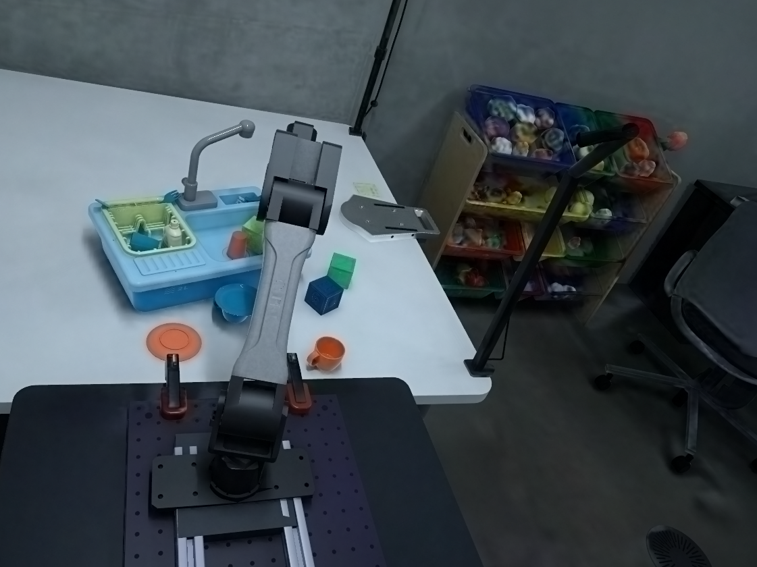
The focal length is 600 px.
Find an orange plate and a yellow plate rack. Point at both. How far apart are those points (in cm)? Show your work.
Orange plate: at (190, 341), depth ≈ 110.1 cm
Yellow plate rack: at (123, 212), depth ≈ 121.4 cm
Offset across the image ≈ 29.4 cm
Depth offset = 121.4 − 110.1 = 11.3 cm
Total distance = √(offset across the image² + depth offset²) = √(29.4² + 11.3²) = 31.5 cm
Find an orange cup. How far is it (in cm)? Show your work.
Position in the image: (333, 350)
Edge pixels: (319, 368), (336, 338)
Apparent span = √((336 − 319)² + (368 − 338)²) = 34 px
True span ≈ 6.6 cm
Distance from the camera = focal length × true span ÷ apparent span = 600 × 6.6 ÷ 34 = 116.5 cm
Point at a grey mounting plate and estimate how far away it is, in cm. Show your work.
Position in the image: (397, 222)
Edge pixels: (339, 213), (439, 234)
Apparent span = √((439 − 339)² + (234 − 213)²) = 102 px
True span ≈ 28.5 cm
Distance from the camera = focal length × true span ÷ apparent span = 600 × 28.5 ÷ 102 = 167.6 cm
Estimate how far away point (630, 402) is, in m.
2.368
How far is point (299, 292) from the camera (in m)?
1.313
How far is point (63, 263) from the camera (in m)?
1.182
